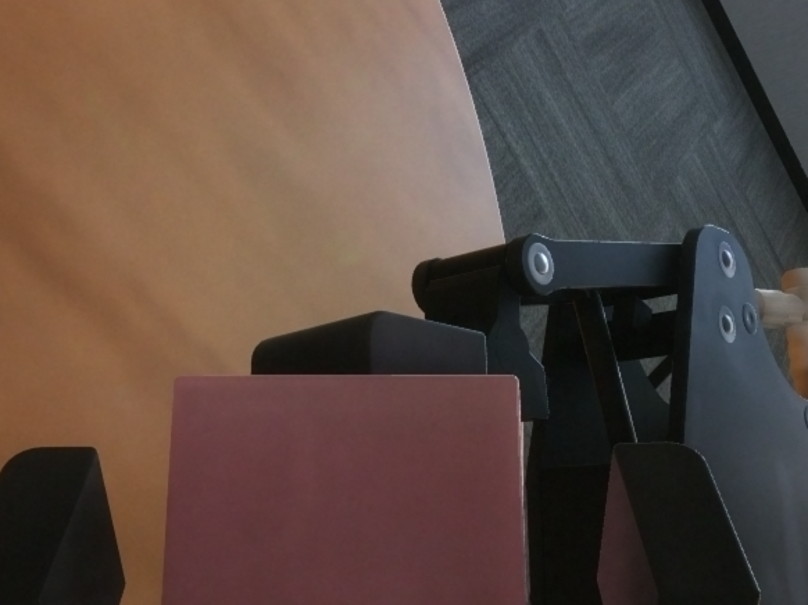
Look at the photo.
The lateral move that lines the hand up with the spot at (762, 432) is 5.7 centimeters to the right.
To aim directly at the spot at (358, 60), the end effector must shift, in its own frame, down.
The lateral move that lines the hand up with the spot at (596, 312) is 3.2 centimeters to the right.
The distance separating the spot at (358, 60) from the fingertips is 25.7 centimeters.
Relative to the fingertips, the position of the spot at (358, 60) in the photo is higher.
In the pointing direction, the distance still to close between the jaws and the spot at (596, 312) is 4.9 centimeters.
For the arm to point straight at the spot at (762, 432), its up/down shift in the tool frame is 2.4 centimeters down.
